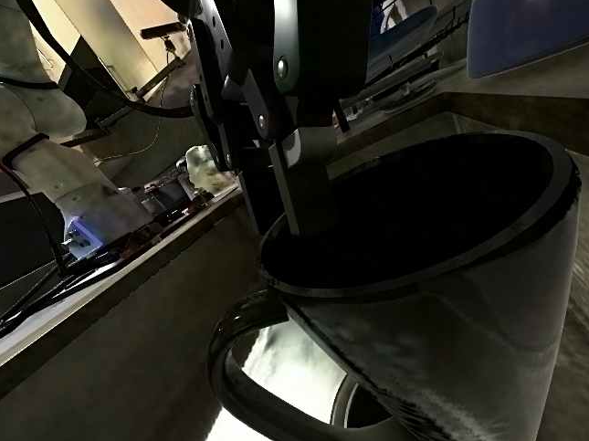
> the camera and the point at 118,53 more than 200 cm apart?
no
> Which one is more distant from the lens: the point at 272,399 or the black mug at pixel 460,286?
the point at 272,399
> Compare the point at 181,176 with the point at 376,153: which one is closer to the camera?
the point at 376,153
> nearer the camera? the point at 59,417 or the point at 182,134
the point at 59,417
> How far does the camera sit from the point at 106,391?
about 22.7 cm
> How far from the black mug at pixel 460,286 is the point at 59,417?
about 33.6 cm
